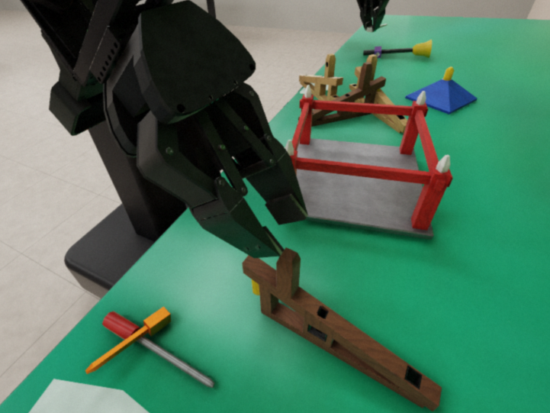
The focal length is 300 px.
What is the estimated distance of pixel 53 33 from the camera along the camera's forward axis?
0.593 feet

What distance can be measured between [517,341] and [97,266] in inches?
43.55

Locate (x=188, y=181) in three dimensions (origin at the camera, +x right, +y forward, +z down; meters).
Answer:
(-0.048, 0.164, -0.015)

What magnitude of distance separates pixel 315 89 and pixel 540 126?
40.3 centimetres

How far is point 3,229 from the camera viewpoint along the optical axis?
147.8 cm

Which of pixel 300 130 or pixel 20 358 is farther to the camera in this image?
pixel 20 358

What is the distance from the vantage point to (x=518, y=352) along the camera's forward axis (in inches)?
11.32

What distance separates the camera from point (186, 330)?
29.5 centimetres

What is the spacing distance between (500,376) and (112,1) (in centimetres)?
37.5

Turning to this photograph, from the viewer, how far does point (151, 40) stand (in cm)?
13.6

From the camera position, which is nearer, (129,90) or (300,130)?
(129,90)

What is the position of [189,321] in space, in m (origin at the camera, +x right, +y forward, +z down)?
(-0.085, 0.301, 0.109)

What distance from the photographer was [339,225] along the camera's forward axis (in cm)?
39.0

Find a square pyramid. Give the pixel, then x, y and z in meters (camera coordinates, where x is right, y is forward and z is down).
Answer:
[435, 92], at (0.316, 0.610, -0.230)

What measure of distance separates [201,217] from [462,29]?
1237mm

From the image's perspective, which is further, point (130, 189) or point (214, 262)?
point (130, 189)

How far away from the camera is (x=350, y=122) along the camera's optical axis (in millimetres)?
576

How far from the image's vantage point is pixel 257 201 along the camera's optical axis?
0.421m

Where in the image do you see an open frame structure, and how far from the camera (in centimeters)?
[331, 185], 42.9 centimeters
